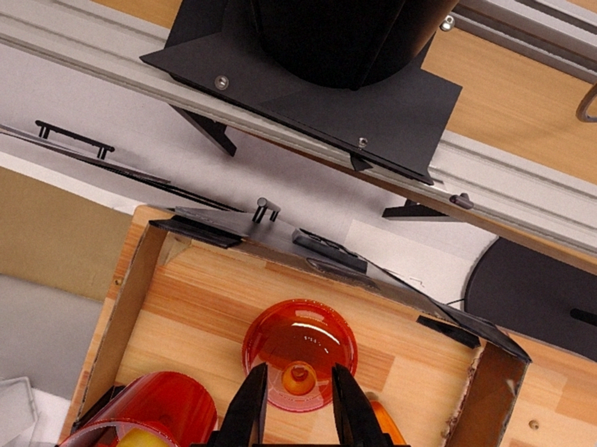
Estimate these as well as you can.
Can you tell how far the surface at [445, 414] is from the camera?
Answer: Around 0.144 m.
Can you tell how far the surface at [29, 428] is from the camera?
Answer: Around 0.143 m.
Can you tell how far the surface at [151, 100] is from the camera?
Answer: Around 0.655 m.
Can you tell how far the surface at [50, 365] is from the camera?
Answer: Around 0.160 m.
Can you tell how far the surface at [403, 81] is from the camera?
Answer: Around 0.113 m.
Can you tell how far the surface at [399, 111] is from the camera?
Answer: Around 0.114 m.
